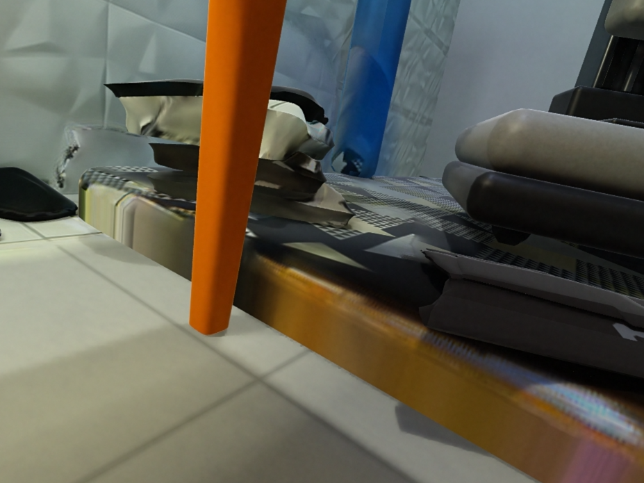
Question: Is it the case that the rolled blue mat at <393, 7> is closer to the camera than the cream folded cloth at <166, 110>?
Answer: No.

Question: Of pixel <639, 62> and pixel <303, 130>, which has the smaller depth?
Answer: Pixel <303, 130>.

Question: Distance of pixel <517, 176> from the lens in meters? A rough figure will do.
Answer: 0.52m.

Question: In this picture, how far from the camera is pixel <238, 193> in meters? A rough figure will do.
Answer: 0.35m.

